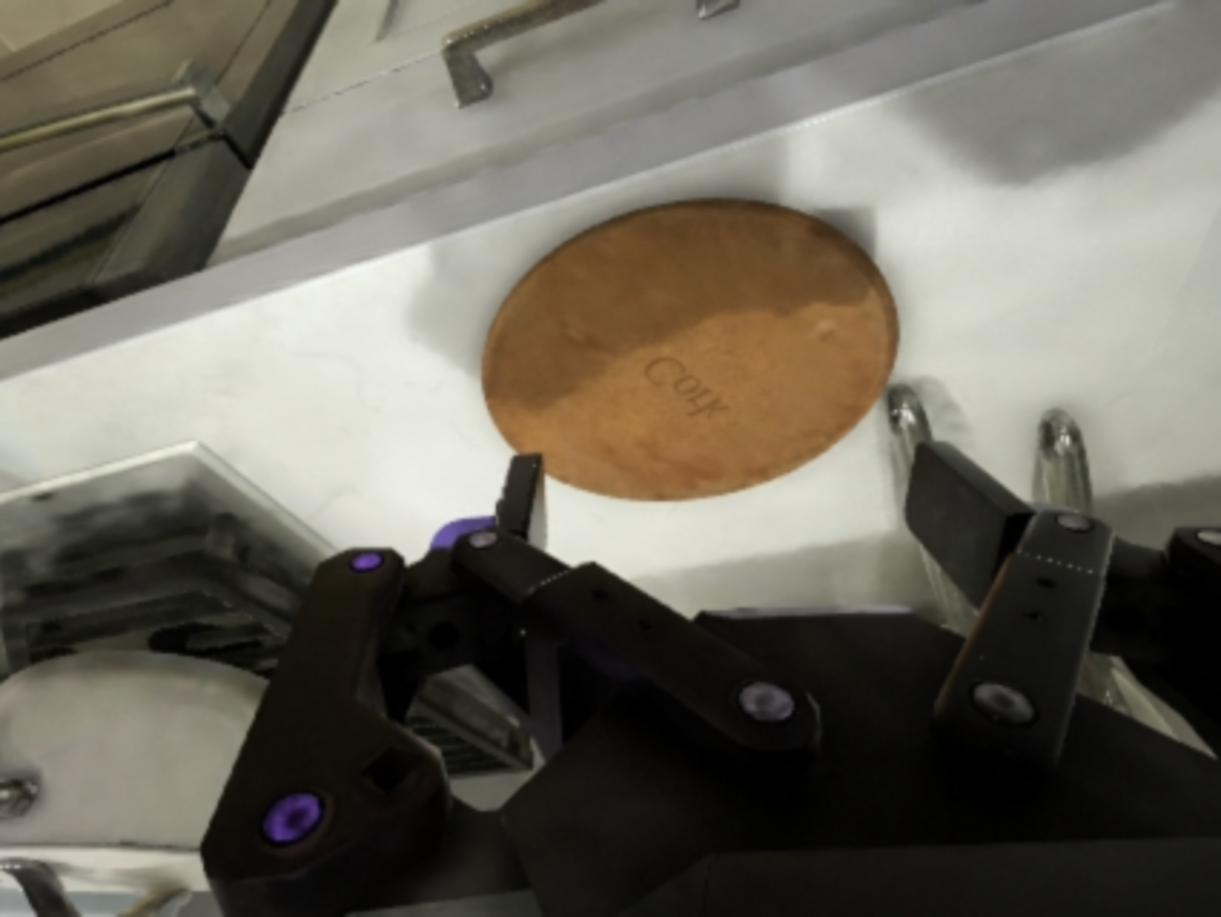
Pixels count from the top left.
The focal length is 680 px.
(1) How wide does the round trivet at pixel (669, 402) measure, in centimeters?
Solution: approximately 17.7 cm
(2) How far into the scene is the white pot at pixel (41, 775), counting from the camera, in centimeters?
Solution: approximately 36.1 cm
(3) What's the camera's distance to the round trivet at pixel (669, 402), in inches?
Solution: approximately 12.4 in
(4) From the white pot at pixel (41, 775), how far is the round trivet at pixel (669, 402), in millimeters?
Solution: approximately 385 mm
